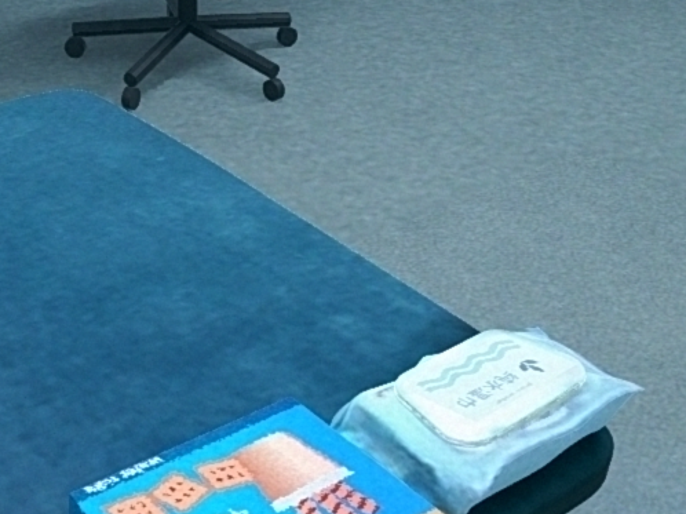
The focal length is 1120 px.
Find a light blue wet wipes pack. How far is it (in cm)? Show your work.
Location: (419, 432)
Endpoints: (449, 350), (532, 472)
Apparent size = √((532 − 449)² + (472 − 350)²) = 148 px
Real size ≈ 9.5 cm
Distance = focal length × real size / apparent size = 1120 × 9.5 / 148 = 71.9 cm
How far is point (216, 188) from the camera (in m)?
1.01
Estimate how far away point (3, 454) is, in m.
0.72
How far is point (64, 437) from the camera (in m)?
0.74
